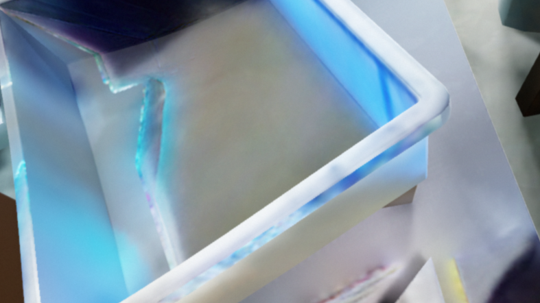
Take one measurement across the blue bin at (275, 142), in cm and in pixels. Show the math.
Physical span: about 20.9 cm
Edge pixels: (15, 200), (394, 40)
Apparent span = sqrt((394 - 15)^2 + (200 - 40)^2) = 411 px
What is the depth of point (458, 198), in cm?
30.1
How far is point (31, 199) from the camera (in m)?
0.26
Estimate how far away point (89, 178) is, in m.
0.33
